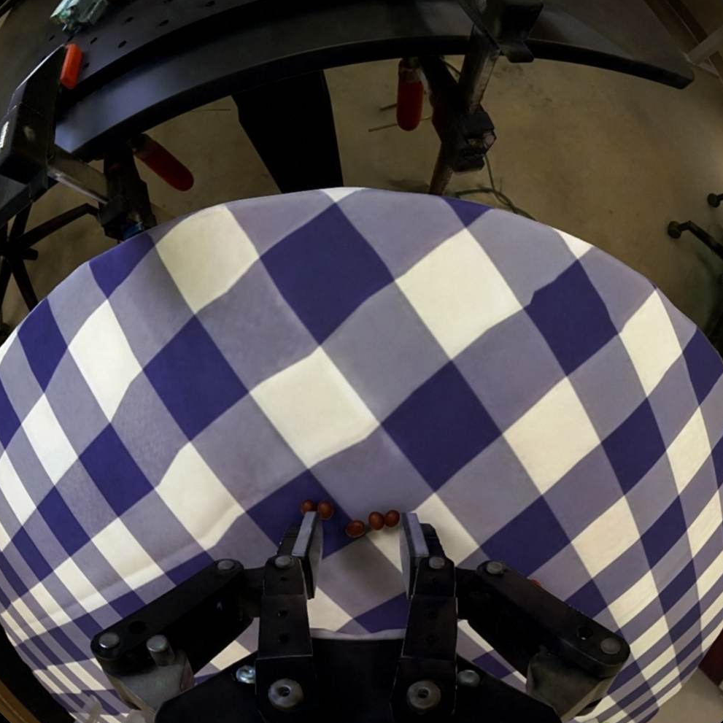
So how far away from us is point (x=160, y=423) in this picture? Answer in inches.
From the lens, point (x=160, y=423) is about 6.0 inches away.
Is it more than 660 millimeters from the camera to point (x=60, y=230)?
yes
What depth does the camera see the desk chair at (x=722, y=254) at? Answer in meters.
Measured from the camera, the desk chair at (x=722, y=254) is 0.711 meters away.
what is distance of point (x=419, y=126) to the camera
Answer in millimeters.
From where the picture was taken, point (x=419, y=126) is about 848 millimeters away.
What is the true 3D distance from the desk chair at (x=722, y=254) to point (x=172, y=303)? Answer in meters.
Point (x=172, y=303) lies at a distance from the desk chair at (x=722, y=254) of about 1.505 meters.
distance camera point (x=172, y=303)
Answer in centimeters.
In this image, the depth of point (x=172, y=303) is roughly 14.8 centimeters.
